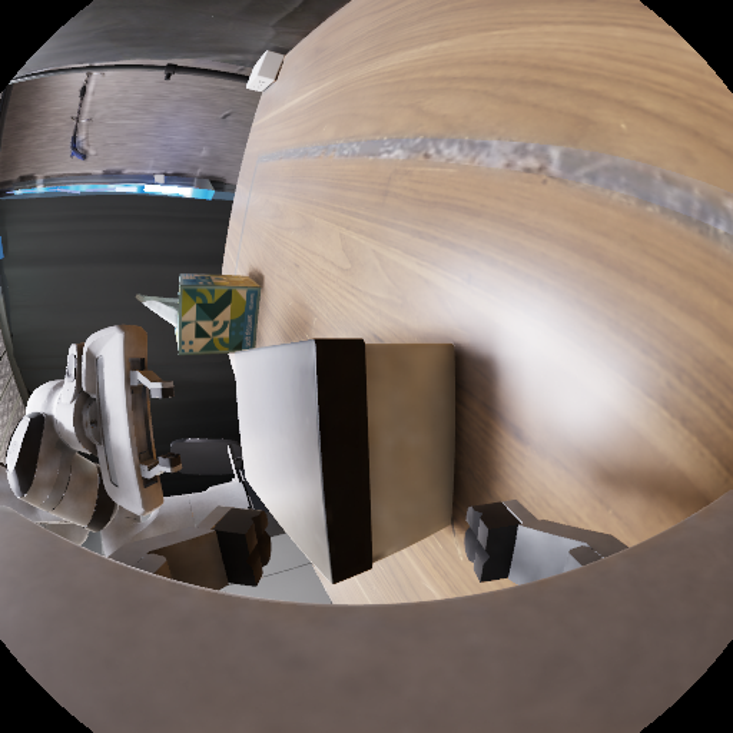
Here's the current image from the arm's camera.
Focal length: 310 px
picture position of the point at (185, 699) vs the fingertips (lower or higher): lower
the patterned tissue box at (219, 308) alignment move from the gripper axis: 223 mm left, 131 mm up
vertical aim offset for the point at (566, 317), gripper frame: 69 mm up
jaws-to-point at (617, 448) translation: 99 mm right, 16 mm up, 9 mm forward
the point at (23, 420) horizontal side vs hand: left
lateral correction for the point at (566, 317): 83 mm right
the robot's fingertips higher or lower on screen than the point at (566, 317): lower
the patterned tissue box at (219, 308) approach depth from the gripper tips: 354 mm
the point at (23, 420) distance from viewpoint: 213 mm
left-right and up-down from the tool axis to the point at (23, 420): 417 mm left, 19 mm down
